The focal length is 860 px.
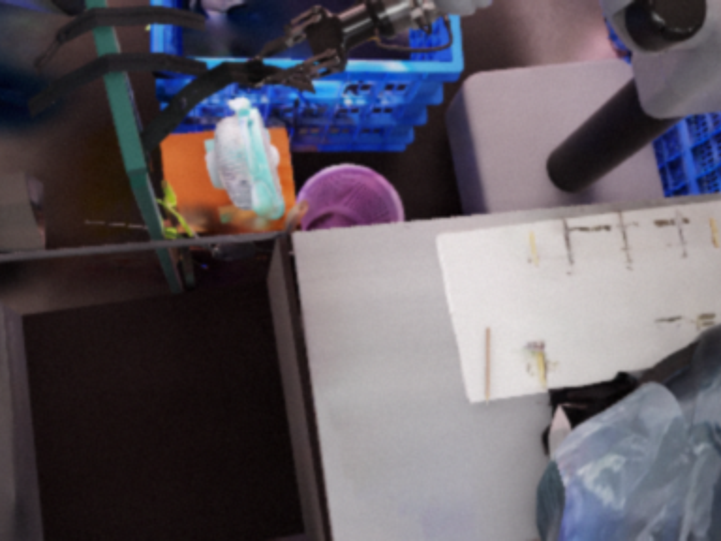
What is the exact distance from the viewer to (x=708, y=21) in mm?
1304

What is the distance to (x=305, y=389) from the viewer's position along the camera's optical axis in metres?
1.53

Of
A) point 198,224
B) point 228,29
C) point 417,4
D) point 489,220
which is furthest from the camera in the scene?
point 228,29

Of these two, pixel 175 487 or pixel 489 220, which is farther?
pixel 175 487

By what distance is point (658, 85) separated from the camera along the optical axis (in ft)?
5.13

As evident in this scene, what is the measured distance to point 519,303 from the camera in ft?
5.21

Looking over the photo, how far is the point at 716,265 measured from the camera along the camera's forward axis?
166.2 cm

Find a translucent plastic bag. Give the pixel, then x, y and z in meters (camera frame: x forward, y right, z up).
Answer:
(695, 472), at (1.438, 0.552, -0.333)

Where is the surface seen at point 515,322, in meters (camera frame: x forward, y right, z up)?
(1.581, 0.282, -0.094)

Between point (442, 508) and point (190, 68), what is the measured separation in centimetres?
85.1

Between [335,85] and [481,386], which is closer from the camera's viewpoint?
[481,386]

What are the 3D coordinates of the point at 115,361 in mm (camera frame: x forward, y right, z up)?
(1948, -559, -208)

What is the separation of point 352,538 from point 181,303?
0.77 m

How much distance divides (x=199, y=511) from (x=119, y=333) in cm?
44.3

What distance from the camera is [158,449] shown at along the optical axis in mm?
1924

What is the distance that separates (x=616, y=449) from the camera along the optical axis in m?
1.43

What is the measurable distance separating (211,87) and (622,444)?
0.87 m

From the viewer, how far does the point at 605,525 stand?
1415 mm
